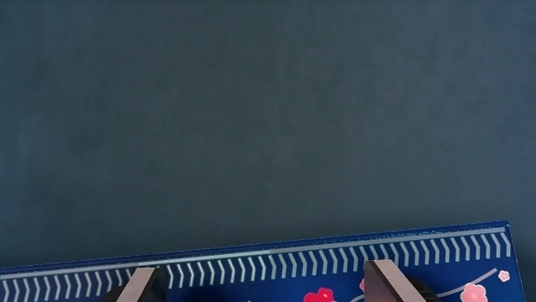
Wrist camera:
(1) if the hand moves 10 centimeters straight ahead, does it still fall short of point (342, 15)
(Y/N)
Solution: N
(2) For the next grasp on point (26, 207), shift left or shift right?
Solution: left
(3) Point (260, 185) within 9 centimeters of the fingers' ends? (Y/N)
Solution: Y
(4) Need to align with point (342, 15): what's my horizontal and vertical correction? Give it in centimetres.
Solution: right: 2.8 and up: 8.3
(5) What's the approach distance from the fingertips to point (26, 207)? Give it in centimetres.
Solution: 4.7
(6) Need the vertical delta between the gripper's pointing axis and point (26, 207) in end-effector coordinates. Give it in centimetres.
Solution: up: 1.5
